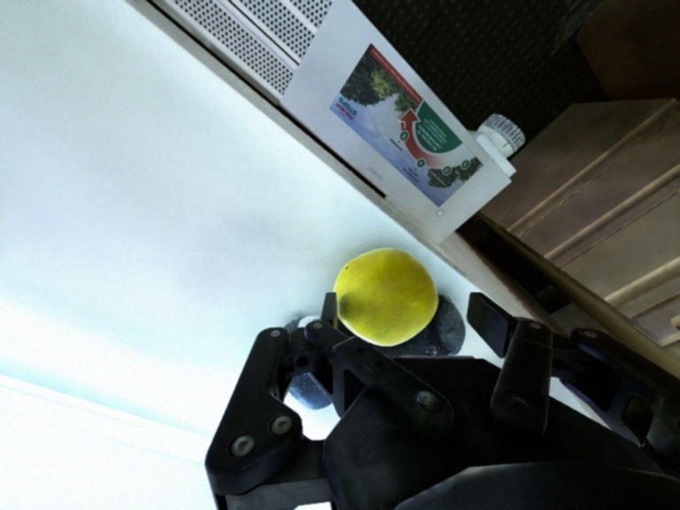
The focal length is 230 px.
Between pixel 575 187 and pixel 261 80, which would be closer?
pixel 261 80

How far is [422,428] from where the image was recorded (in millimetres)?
61

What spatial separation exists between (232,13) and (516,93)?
89.7cm

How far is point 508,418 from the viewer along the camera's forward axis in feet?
0.20

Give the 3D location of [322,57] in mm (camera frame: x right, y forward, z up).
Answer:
(-19, 258, 218)

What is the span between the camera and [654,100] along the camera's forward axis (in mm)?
515

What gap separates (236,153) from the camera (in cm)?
15.6

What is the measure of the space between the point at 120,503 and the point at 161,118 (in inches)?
14.31

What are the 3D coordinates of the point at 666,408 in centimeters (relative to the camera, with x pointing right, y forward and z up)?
(9.2, 6.6, -4.3)

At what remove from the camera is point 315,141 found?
306 mm

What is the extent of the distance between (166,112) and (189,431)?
1.490 ft

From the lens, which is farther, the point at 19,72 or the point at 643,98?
the point at 643,98

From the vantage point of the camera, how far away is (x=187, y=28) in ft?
0.82

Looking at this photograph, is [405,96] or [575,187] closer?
[405,96]

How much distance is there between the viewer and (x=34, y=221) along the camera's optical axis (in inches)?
7.31

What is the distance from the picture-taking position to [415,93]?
0.27 m

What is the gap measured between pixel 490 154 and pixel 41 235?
47.5 cm
